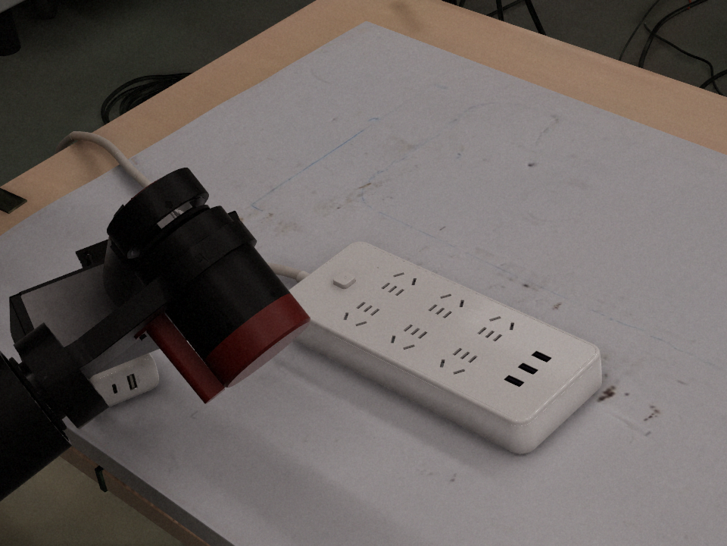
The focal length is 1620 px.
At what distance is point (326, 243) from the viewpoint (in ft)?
3.94

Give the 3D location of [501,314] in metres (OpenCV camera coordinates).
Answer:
(0.090, 0.027, 1.066)

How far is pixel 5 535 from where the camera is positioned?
1.90m

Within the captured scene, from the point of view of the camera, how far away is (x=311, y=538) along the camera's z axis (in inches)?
38.04

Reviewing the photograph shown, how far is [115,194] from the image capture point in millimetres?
1287

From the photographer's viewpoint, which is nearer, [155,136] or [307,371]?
[307,371]

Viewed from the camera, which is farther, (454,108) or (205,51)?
(205,51)

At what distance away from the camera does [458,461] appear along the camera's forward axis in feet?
3.29

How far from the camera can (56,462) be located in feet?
6.54

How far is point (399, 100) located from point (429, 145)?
76 millimetres

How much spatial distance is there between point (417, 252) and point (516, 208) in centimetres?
8.7

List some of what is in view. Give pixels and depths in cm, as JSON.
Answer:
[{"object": "white power strip cord", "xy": [138, 179], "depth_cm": 128.0}]

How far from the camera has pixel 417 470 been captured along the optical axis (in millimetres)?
1001

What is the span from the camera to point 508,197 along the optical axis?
4.003 ft

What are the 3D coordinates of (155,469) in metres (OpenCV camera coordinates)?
(-0.132, 0.125, 1.028)

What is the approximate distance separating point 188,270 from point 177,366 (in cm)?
5.0

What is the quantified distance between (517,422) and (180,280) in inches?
11.81

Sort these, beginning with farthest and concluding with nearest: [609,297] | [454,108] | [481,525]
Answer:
[454,108] > [609,297] > [481,525]
